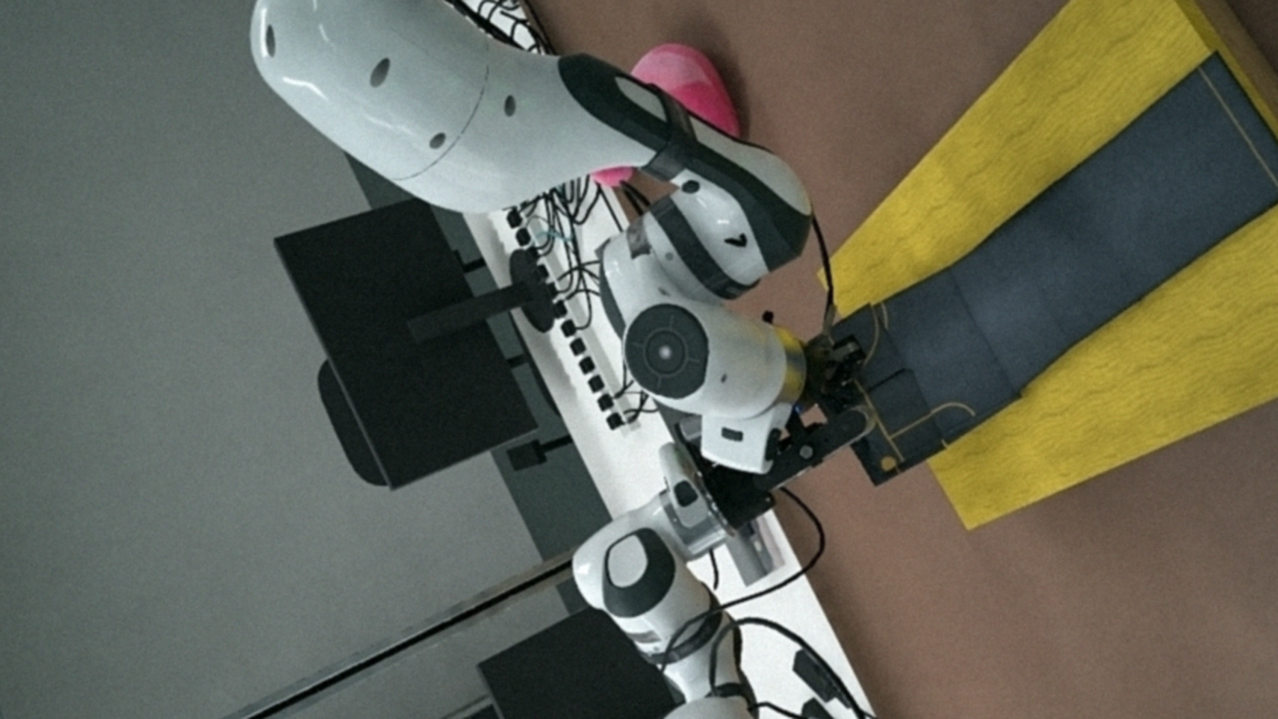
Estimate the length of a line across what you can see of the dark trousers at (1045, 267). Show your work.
Actual size ≈ 13.2 cm
Endpoints: (1010, 218), (1092, 332)
Size in pixels = √((1092 − 1010)² + (332 − 218)²) = 140 px
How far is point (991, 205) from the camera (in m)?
0.962
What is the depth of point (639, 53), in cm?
153.6
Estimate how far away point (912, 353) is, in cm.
104.9
